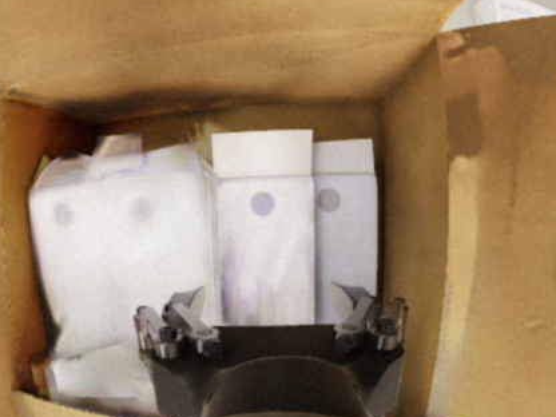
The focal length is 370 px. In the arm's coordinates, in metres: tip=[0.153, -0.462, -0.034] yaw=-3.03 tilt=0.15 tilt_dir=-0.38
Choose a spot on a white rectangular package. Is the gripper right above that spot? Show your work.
White rectangular package: at (63, 258)
Where the gripper would land: (272, 274)
Gap right in the image ≈ -0.162 m
Gap up in the image ≈ 0.019 m
Image right, in the arm's axes = (cos(yaw), sin(yaw)) = (cos(-3.03), sin(-3.03)) = (-0.994, -0.111)
Image up, in the arm's axes = (-sin(yaw), cos(yaw)) = (0.111, -0.994)
Move = gap right * image right + gap up * image up = -0.162 * (-0.994, -0.111) + 0.019 * (0.111, -0.994) = (0.163, -0.001) m
Goal = tip + move = (0.153, -0.462) + (0.163, -0.001) = (0.316, -0.463) m
Distance to move = sqrt(0.163^2 + (-0.001)^2) = 0.163 m
Lined up (within 0.02 m)? 0.163 >= 0.02, so no
